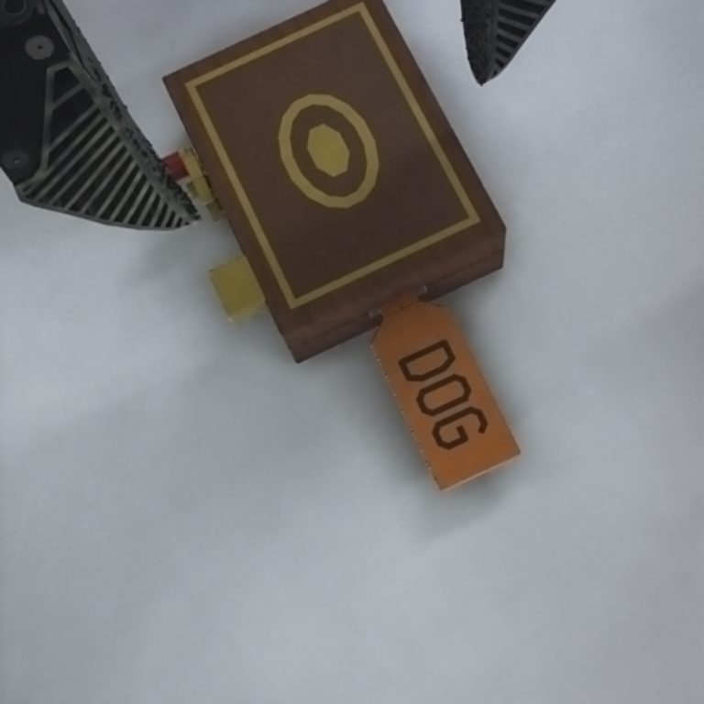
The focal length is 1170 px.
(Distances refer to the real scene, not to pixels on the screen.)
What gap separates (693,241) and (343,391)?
0.102 meters

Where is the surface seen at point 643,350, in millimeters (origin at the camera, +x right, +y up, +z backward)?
(77, 0, -306)

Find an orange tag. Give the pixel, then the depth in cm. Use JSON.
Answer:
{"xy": [451, 433], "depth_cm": 29.0}

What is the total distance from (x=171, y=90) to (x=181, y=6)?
52mm

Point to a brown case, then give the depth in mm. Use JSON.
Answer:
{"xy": [350, 148], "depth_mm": 298}

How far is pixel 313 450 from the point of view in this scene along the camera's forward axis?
0.307 m

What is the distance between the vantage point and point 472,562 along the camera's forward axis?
0.296 metres

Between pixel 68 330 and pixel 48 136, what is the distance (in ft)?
0.337

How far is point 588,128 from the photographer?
0.325 metres

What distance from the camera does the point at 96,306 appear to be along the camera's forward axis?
12.76 inches

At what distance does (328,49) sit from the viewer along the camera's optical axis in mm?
307

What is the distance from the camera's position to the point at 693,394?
302 mm

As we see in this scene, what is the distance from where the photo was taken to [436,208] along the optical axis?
292 millimetres

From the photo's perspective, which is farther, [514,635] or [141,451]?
[141,451]

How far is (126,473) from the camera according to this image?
1.018ft

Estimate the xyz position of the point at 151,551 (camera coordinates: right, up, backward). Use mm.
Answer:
(-52, -52, -304)

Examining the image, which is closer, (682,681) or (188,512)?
(682,681)

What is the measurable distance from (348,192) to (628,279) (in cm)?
7.9
